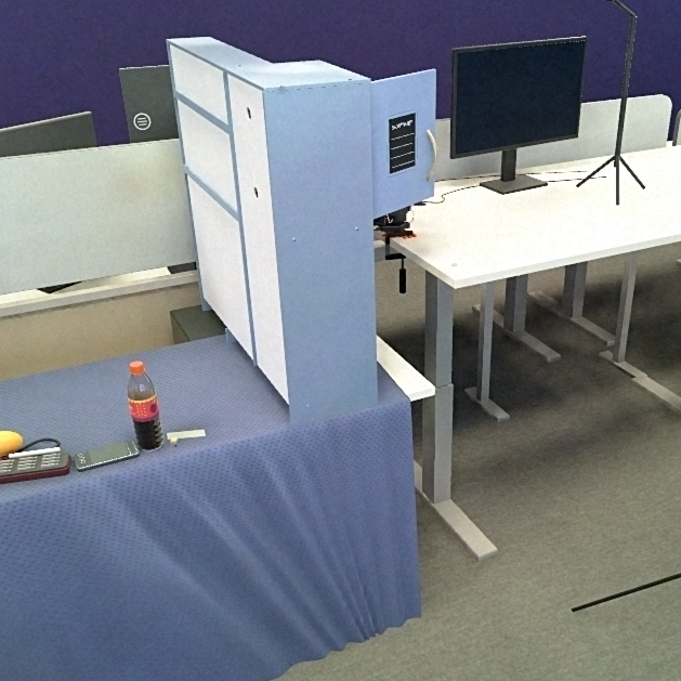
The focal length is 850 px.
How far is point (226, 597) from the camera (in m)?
2.206
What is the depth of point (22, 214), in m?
2.434
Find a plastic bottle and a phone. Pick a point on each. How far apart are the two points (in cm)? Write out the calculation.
Plastic bottle: pixel (147, 400), depth ≈ 195.4 cm
Phone: pixel (86, 463), depth ≈ 195.5 cm
Offset across the image ≈ 20.6 cm
Depth offset = 195.5 - 195.4 = 0.1 cm
Straight-line distance = sqrt(offset across the image^2 + depth offset^2) = sqrt(20.6^2 + 0.1^2) = 20.6 cm
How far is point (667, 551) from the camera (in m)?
2.822
